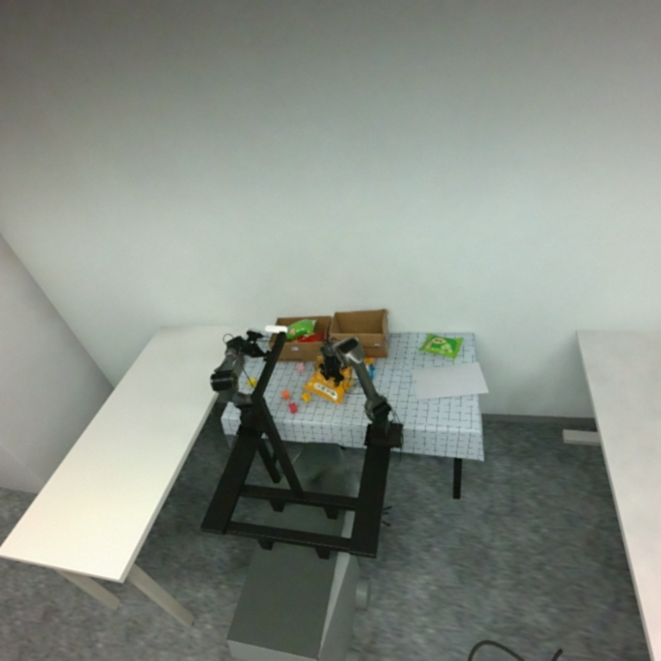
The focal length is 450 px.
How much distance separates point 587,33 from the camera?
1454 millimetres

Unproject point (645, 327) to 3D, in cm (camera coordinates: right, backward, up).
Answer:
(152.5, -217.1, 1.5)

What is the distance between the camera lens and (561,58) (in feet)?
4.96

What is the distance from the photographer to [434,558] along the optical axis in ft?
7.54

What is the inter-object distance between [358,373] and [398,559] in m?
1.18

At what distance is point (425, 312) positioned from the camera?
2.35 metres

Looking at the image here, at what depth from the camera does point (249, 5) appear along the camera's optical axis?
157.0cm

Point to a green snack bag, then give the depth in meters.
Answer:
(451, 347), 2.249 meters

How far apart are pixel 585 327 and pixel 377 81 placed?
5.032 ft

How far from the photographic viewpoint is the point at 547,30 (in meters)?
1.47

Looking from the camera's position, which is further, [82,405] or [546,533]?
[82,405]

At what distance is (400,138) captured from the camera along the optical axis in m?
1.78

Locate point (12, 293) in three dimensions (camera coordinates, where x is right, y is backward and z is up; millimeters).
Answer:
(-1836, -2593, 216)

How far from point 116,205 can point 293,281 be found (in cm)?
95.9

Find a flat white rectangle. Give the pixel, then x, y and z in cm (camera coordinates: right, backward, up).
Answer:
(447,379), at (56.8, -217.2, -23.5)

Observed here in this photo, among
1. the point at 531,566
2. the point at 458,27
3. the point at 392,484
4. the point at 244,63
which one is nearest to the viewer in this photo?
the point at 458,27

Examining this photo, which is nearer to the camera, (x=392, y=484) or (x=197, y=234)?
(x=197, y=234)

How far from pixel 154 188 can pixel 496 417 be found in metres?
2.34

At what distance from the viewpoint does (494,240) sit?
2.01 m
